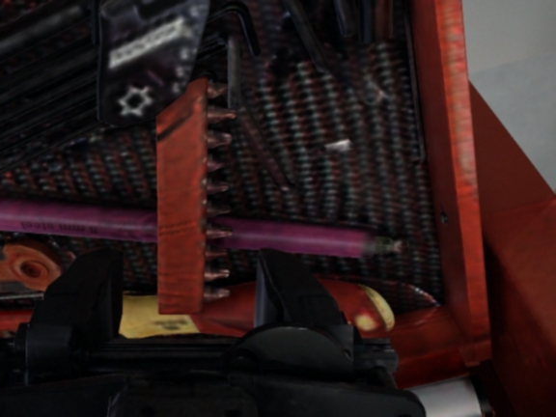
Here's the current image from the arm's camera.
Fingertip proximity: the surface at (60, 82) or the red bit holder seen at (182, 197)? -> the red bit holder seen at (182, 197)
is it lined up with the surface at (219, 12) within 4 centimetres or not
(Y/N) -> N
How far does the surface at (219, 12) lie from the point of view of this shot, in cm? Say it as you would aloud. -> twenty-one centimetres
